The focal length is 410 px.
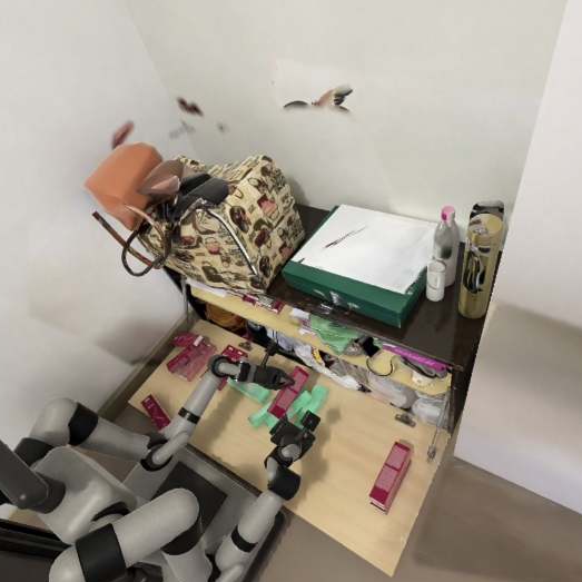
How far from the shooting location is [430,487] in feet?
3.92

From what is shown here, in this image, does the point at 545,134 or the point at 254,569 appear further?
the point at 254,569

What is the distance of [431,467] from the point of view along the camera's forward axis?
120.4 centimetres

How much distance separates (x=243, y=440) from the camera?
1.41 metres

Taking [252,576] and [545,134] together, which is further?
[252,576]

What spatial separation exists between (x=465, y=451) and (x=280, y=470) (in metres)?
0.58

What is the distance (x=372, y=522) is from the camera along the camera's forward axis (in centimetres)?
114.8

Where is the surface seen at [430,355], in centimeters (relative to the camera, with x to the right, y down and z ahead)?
(33.6, 15.6, 96.1)

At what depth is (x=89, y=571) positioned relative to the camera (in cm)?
68.6

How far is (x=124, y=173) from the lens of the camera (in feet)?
3.27

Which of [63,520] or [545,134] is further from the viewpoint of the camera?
[63,520]

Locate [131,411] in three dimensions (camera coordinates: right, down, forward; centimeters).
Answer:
(-62.8, 47.8, 163.6)

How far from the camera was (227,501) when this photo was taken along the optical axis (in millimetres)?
1128

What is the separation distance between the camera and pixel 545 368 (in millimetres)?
708

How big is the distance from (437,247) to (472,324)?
209mm

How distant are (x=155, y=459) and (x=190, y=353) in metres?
0.61

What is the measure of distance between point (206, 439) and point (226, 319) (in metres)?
0.47

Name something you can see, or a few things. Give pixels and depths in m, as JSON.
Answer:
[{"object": "dark magenta box", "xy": [387, 481], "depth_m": 1.102}, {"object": "tan leather handbag", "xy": [154, 180], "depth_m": 1.000}, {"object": "white rectangular slab", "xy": [364, 256], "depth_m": 1.120}, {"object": "beige patterned bag", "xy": [257, 208], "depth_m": 1.091}]
